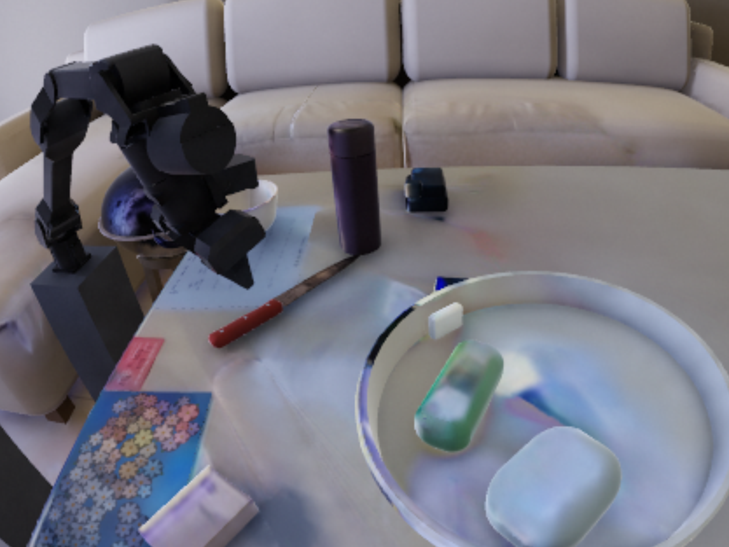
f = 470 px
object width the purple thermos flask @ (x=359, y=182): 0.060 m.
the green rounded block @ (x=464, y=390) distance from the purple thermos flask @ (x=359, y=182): 0.369 m.
